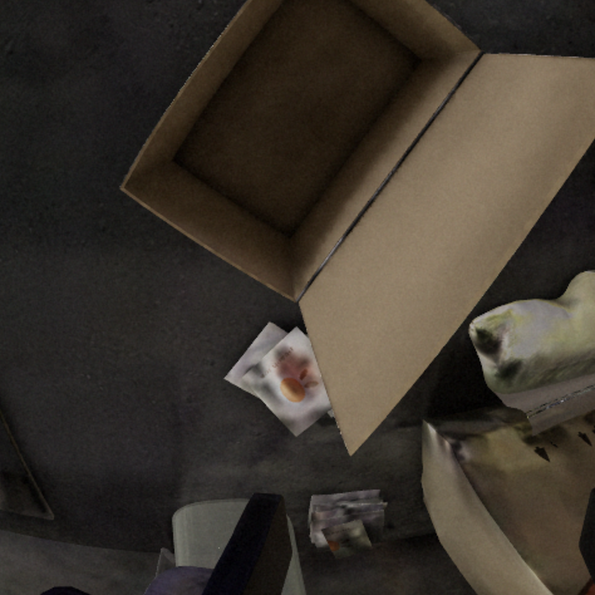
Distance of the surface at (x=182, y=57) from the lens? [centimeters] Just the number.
22.4

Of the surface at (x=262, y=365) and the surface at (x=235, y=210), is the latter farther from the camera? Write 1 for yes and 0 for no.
0

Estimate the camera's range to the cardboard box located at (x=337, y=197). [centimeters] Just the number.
22.1

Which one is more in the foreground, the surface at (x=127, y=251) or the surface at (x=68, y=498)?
surface at (x=127, y=251)

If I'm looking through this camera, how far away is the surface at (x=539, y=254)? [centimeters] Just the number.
28.7

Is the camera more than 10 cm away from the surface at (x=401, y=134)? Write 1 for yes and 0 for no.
1

